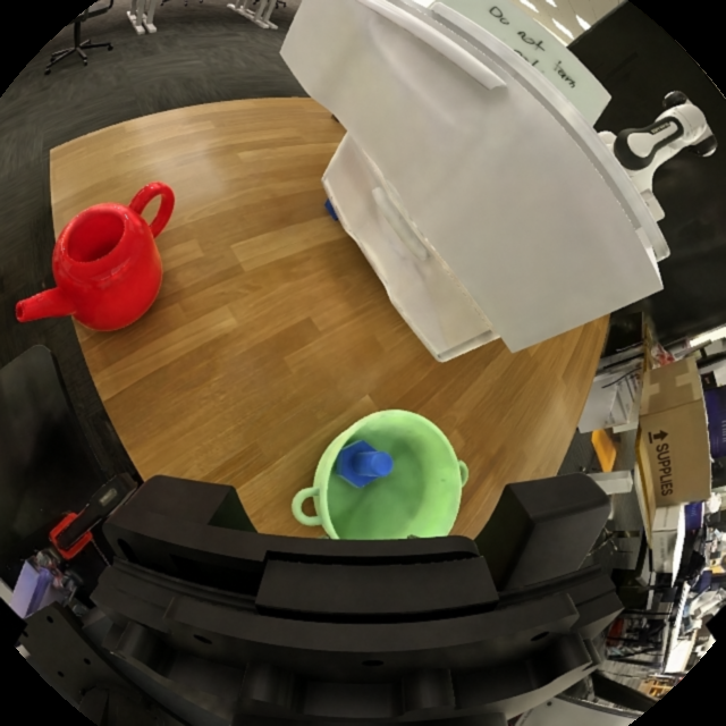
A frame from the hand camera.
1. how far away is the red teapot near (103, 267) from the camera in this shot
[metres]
0.17 meters.
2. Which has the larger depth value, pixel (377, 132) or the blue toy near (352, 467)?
The blue toy near (352, 467).
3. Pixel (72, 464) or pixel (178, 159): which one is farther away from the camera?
Pixel (178, 159).
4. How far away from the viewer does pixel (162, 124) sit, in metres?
0.31 meters.
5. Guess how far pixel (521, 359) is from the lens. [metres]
0.50 meters.
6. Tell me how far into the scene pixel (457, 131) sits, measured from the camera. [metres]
0.09 meters.
